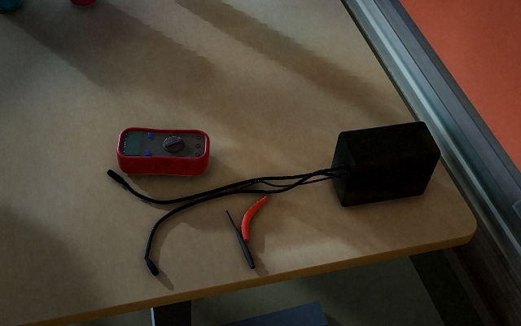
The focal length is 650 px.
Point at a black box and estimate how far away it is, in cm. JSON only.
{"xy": [391, 167], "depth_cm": 95.9}
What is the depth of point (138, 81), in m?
1.16
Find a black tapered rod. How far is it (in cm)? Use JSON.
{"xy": [247, 255], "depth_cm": 93.6}
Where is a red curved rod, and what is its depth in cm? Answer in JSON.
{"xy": [247, 218], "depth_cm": 97.7}
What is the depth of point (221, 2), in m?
1.33
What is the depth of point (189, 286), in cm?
90.8
